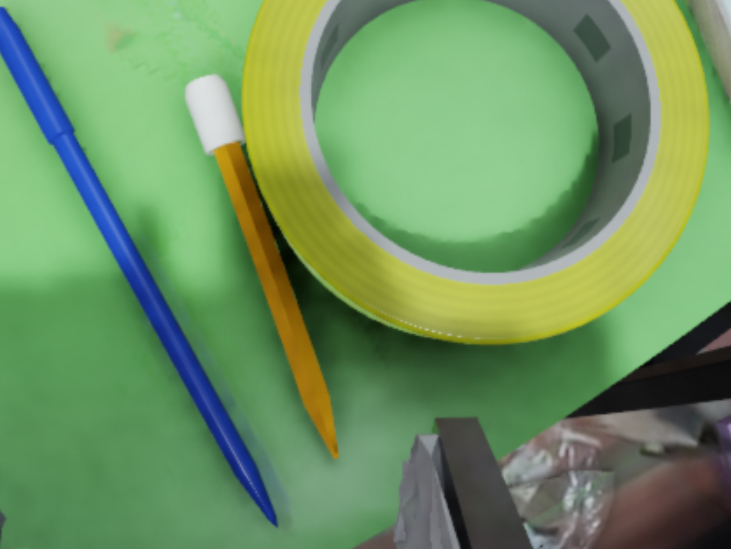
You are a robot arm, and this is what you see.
> Could you estimate how far the spot at pixel (x=105, y=441) is from the camera?
A) 1.03 m
B) 0.24 m
C) 0.63 m
D) 0.39 m
B) 0.24 m
> What distance is the pencil at (x=215, y=104) from the camera at?
A) 0.23 m
B) 0.13 m
C) 0.40 m
D) 0.08 m
A) 0.23 m
> Need depth of the blue pen at (x=128, y=259) from the camera.
A) 0.05 m
B) 0.02 m
C) 0.23 m
D) 0.11 m
C) 0.23 m
> From where this photo was taken, how far away is the yellow tape roll at (x=616, y=60)?
A) 0.32 m
B) 0.10 m
C) 0.15 m
D) 0.22 m
D) 0.22 m
> What depth does the camera see the spot at pixel (x=48, y=523) at?
A) 0.24 m
B) 0.49 m
A) 0.24 m
> What is the distance between the camera and the spot at pixel (x=312, y=34)?
A) 0.20 m
B) 0.41 m
C) 0.84 m
A) 0.20 m
> Which has the larger depth value, the spot at pixel (x=551, y=58) or the spot at pixel (x=343, y=245)?
A) the spot at pixel (x=551, y=58)
B) the spot at pixel (x=343, y=245)
A) the spot at pixel (x=551, y=58)
> The spot at pixel (x=651, y=308) closer than 0.17 m to the lens?
A) Yes
B) No
B) No
